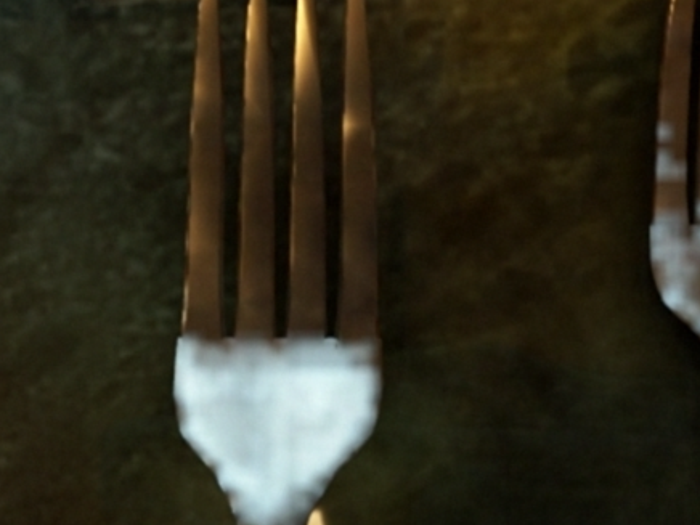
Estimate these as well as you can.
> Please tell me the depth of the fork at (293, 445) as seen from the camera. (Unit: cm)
9.6cm.
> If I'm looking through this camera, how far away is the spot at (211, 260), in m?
0.100m.
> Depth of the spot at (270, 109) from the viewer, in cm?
9.9cm.
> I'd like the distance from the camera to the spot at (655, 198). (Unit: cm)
13.5cm.
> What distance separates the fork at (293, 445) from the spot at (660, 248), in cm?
6.9cm.
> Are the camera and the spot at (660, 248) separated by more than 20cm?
No.
